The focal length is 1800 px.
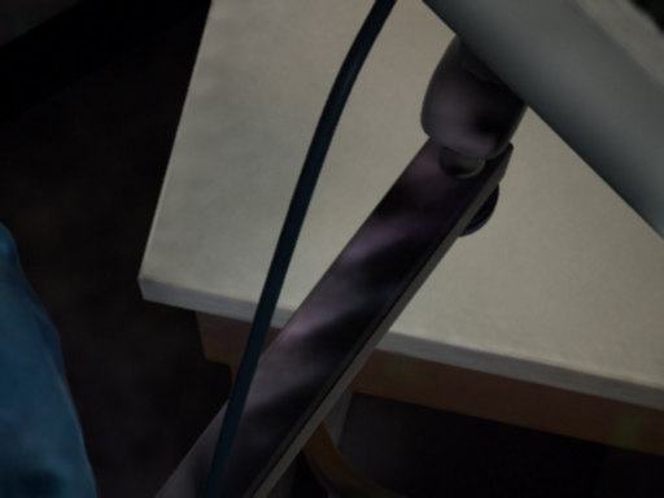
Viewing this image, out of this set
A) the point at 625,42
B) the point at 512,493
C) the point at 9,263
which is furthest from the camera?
the point at 512,493

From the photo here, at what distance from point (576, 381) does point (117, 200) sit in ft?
3.13

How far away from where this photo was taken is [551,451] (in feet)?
4.77

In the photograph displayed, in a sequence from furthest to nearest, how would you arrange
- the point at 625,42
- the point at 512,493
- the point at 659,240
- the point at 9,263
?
the point at 512,493 > the point at 9,263 > the point at 659,240 > the point at 625,42

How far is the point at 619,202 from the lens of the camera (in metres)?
0.61

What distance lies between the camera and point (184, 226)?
608 mm

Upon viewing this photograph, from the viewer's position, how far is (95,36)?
1498 millimetres

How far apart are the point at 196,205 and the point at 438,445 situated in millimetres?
872

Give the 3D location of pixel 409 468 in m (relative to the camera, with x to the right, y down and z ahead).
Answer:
(0.062, 0.176, 1.449)

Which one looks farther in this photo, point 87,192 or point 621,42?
point 87,192

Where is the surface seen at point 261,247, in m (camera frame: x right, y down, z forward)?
(-0.024, -0.001, 0.606)

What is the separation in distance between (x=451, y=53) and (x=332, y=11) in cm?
20.3

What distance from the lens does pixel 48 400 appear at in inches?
24.46

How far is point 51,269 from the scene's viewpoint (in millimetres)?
1502

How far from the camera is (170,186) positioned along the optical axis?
612 millimetres

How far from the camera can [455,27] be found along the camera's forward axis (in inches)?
15.43

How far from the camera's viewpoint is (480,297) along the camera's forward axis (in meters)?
0.60

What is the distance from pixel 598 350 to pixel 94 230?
3.151ft

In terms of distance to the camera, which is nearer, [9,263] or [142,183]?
[9,263]

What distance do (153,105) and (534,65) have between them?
3.882 feet

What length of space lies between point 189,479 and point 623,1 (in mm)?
166

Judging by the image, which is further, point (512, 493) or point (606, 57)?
point (512, 493)

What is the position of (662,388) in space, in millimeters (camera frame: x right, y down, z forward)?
(109, 46, 595)
